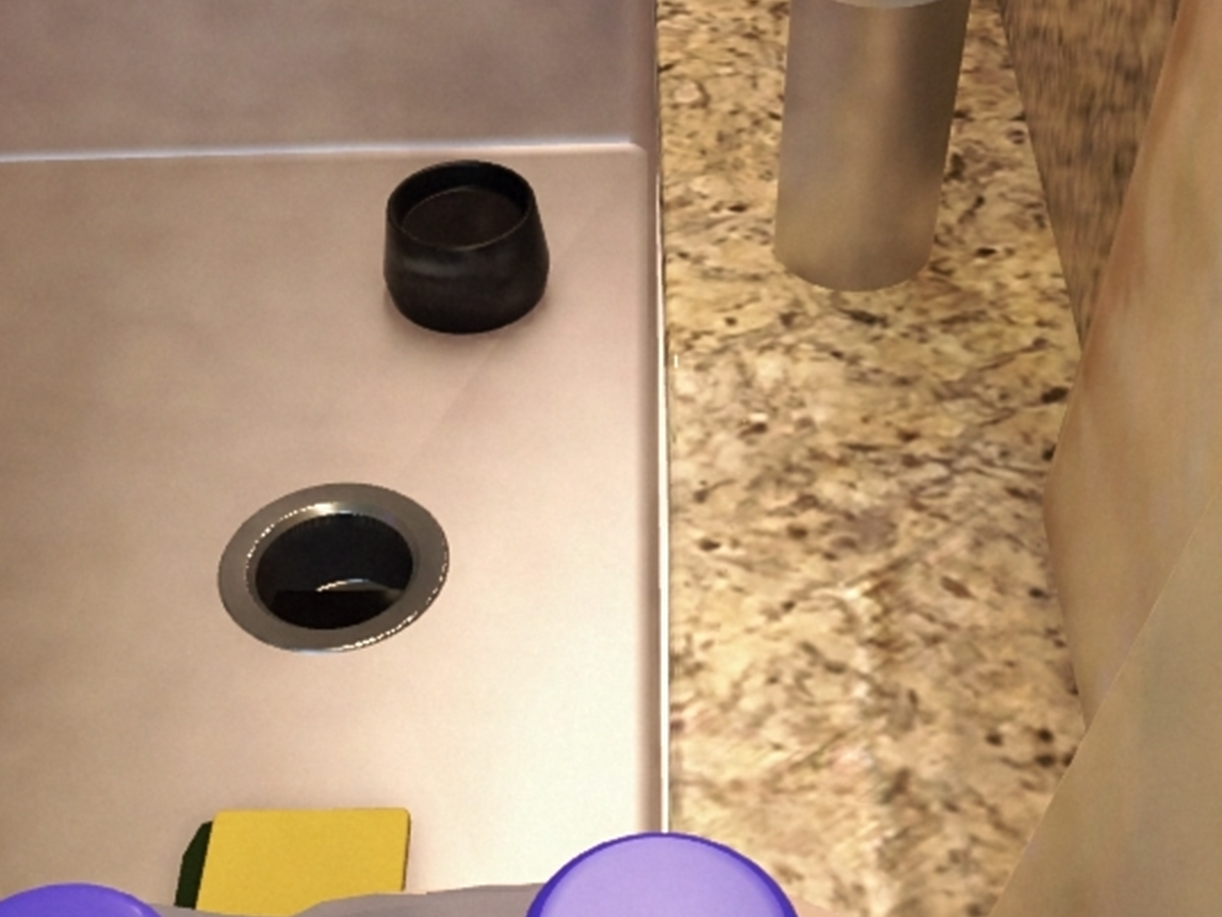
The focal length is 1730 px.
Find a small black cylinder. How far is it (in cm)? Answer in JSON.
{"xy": [452, 249], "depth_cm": 70.3}
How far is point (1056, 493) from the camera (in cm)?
43.7
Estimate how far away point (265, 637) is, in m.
0.633
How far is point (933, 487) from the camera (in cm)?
46.2
